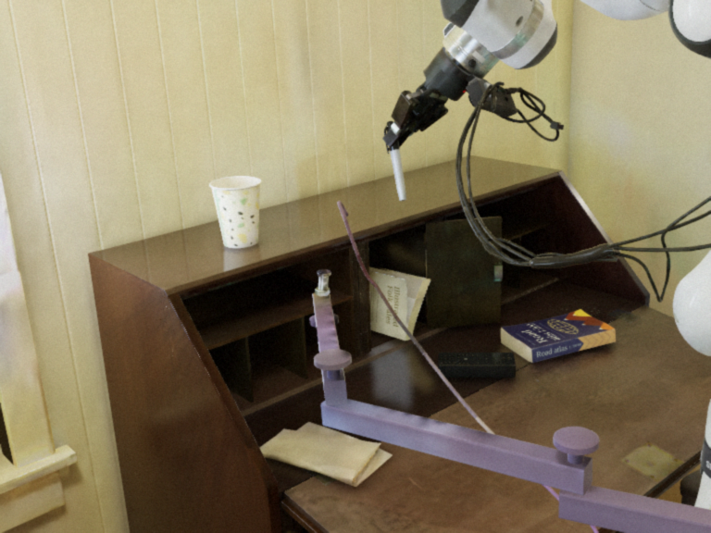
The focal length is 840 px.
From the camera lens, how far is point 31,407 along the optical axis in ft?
4.79

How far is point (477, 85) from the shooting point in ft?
4.15

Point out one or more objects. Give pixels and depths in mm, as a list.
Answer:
- paperback book (531, 341): 1562 mm
- remote control (491, 361): 1503 mm
- folded cream sheet (330, 443): 1297 mm
- small cabinet door (461, 255): 1660 mm
- white speckled paper cup (243, 193): 1411 mm

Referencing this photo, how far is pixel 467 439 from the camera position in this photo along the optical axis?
68.8 cm

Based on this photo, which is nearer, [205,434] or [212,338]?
[205,434]

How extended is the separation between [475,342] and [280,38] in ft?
2.33

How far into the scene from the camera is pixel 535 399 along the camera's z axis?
4.727 feet

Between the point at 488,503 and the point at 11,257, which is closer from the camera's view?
the point at 488,503

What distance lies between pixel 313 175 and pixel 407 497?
0.80 m

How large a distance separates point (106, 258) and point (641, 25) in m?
1.46

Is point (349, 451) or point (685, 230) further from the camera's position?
point (685, 230)

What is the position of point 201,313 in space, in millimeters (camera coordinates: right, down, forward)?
(-274, 83, 1492)

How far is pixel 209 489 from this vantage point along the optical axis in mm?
1323

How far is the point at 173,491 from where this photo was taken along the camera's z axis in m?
1.43

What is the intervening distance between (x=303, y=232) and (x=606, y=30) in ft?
3.78

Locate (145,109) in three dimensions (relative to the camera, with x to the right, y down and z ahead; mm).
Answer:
(-374, -280, 1499)

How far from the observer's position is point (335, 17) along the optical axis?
173.3cm

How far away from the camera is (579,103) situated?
7.592 ft
